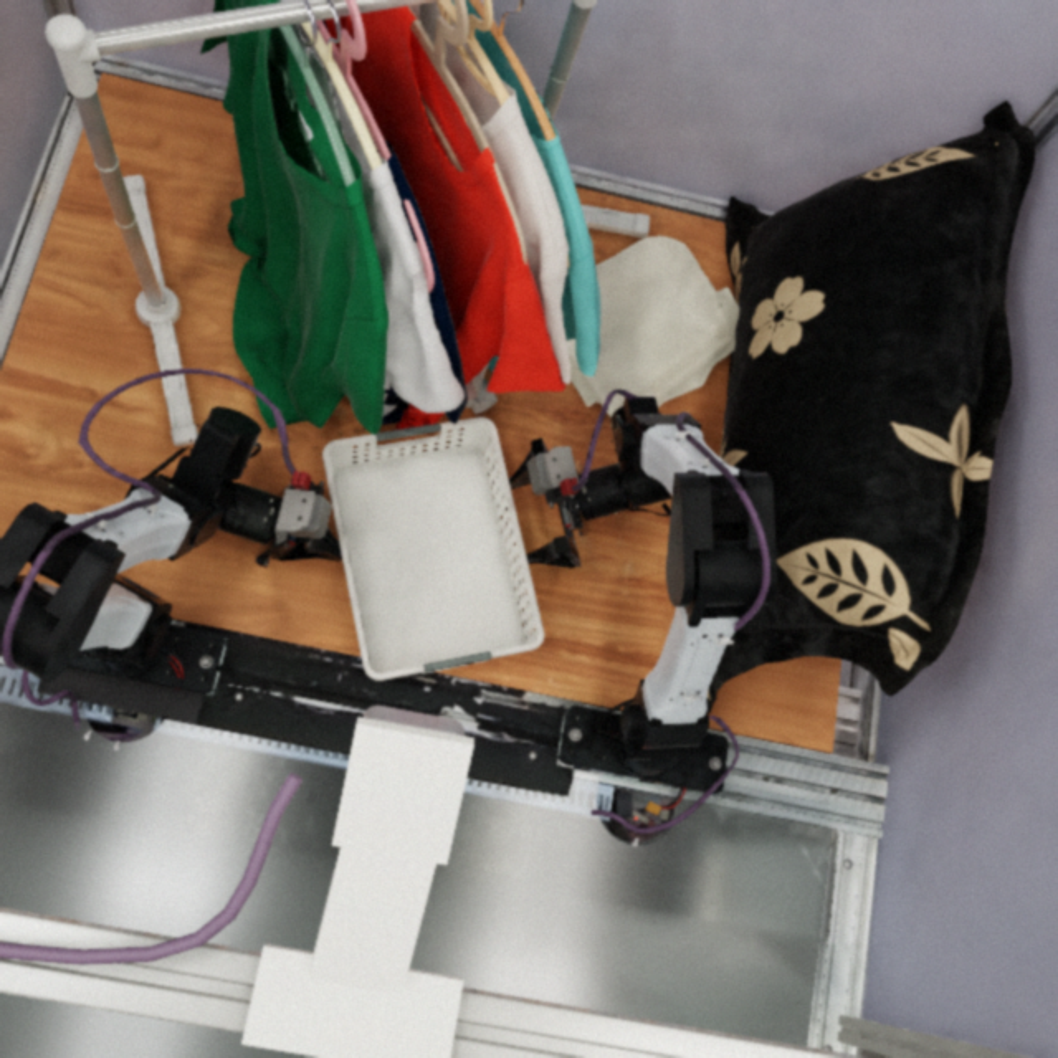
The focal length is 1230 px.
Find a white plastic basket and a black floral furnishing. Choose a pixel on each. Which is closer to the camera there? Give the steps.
White plastic basket: at (448, 604), depth ≈ 150.2 cm
Black floral furnishing: at (865, 395), depth ≈ 134.1 cm
Depths: 134.1 < 150.2
Closer: black floral furnishing
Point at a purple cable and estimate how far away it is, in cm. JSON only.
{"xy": [195, 938], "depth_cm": 48.4}
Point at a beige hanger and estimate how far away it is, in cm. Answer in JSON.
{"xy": [438, 60], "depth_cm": 120.2}
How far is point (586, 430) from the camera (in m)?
1.599
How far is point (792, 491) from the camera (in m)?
1.348
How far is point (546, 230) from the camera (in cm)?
120.8
